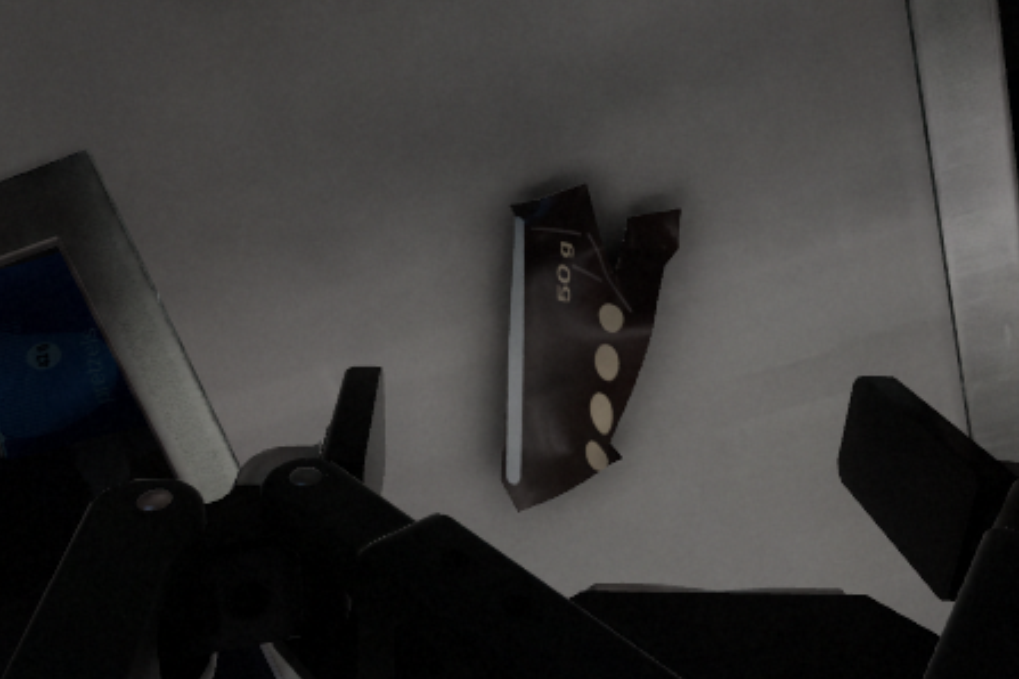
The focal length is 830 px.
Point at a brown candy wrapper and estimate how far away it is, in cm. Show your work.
Location: (550, 393)
Opposite edges: (508, 346), (647, 352)
Size in pixels = √((647 - 508)² + (352 - 346)²) = 139 px
True size ≈ 3.2 cm
Depth = focal length · true size / size in pixels = 830 · 3.2 / 139 = 19.1 cm
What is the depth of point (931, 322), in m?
0.20
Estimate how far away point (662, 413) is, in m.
0.21
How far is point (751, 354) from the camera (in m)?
0.21
